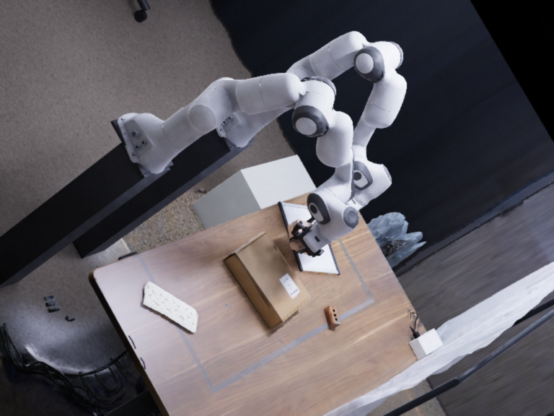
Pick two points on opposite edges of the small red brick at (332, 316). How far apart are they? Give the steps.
Real size ≈ 8.1 cm
Endpoints: (329, 305), (335, 327)
Size in pixels = √((335 - 329)² + (327 - 305)²) = 23 px
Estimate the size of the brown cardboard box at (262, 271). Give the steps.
Real size ≈ 28.0 cm
Endpoints: (243, 244), (291, 314)
Size in pixels = √((291 - 243)² + (314 - 244)²) = 85 px
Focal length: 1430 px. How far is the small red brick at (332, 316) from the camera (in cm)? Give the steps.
Distance from the camera = focal length · real size / size in pixels = 1430 · 8.1 / 23 = 503.6 cm
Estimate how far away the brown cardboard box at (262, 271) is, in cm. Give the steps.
Distance from the camera = focal length · real size / size in pixels = 1430 · 28.0 / 85 = 471.1 cm
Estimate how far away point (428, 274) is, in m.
6.740
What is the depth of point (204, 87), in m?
6.694
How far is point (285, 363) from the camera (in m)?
4.711
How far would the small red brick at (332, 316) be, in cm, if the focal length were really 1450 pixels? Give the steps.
Distance from the camera = focal length · real size / size in pixels = 1450 · 8.1 / 23 = 510.7 cm
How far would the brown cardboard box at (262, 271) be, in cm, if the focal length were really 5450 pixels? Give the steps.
Distance from the camera = focal length · real size / size in pixels = 5450 · 28.0 / 85 = 1795.3 cm
